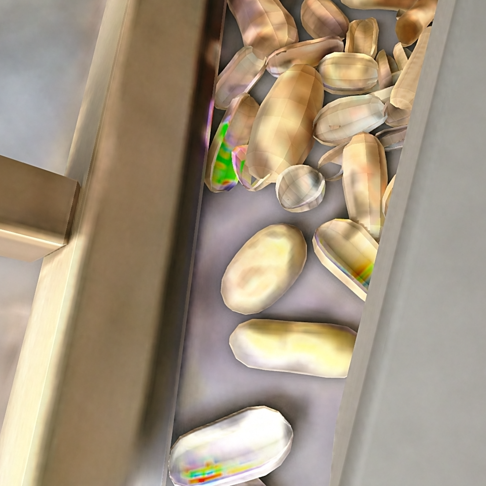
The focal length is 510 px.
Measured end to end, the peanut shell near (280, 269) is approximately 33 millimetres.
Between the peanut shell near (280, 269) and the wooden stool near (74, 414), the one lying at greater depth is the peanut shell.
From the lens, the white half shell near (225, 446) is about 151 millimetres away.
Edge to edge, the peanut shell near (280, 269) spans 20 millimetres.
